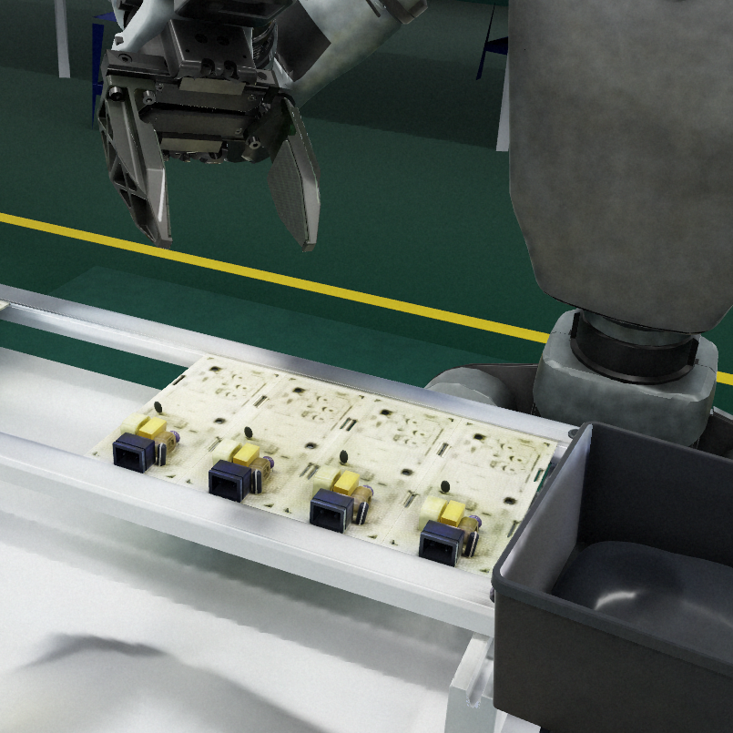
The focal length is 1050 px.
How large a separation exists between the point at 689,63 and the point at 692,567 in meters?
0.29

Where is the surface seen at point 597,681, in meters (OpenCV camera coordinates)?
(0.081, 0.110, 0.368)

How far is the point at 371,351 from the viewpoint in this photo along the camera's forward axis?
7.760ft

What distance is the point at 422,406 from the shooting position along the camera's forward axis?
2.323ft

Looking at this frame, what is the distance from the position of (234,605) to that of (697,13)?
42.3 centimetres

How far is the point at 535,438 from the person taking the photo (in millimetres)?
681

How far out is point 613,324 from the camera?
2.499 ft

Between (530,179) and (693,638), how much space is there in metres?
0.37

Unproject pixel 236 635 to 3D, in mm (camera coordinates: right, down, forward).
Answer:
(-74, 152, 597)

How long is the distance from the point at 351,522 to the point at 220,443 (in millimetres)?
95

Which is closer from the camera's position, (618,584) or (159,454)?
(618,584)

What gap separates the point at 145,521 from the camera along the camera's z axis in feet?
1.99

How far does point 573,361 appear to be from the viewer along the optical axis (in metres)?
0.80

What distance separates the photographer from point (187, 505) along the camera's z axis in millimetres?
598

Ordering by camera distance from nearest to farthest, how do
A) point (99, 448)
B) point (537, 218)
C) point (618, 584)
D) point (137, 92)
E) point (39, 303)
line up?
1. point (618, 584)
2. point (137, 92)
3. point (99, 448)
4. point (537, 218)
5. point (39, 303)

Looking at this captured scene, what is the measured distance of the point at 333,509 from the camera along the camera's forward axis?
57.9 centimetres

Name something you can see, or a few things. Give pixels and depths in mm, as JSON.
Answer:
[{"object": "metal rail", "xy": [310, 547], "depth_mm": 571}, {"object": "cream circuit board", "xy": [285, 422], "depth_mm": 683}]

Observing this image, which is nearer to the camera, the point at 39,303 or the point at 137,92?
the point at 137,92
